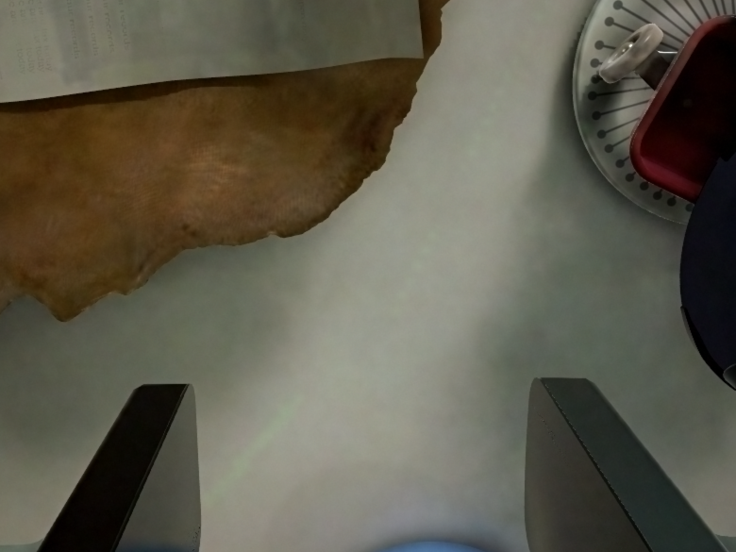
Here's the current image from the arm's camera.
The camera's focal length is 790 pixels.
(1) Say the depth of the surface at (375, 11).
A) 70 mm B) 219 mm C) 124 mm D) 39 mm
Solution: B)
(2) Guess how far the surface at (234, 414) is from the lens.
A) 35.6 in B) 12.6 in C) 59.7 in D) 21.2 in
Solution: B)
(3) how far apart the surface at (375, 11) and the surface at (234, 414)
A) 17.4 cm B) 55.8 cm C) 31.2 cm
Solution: A)
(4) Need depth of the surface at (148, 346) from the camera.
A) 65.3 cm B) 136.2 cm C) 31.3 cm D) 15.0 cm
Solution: C)
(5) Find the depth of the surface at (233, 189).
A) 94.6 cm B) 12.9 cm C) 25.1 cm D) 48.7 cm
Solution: C)
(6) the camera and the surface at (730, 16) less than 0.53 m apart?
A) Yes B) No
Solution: A)
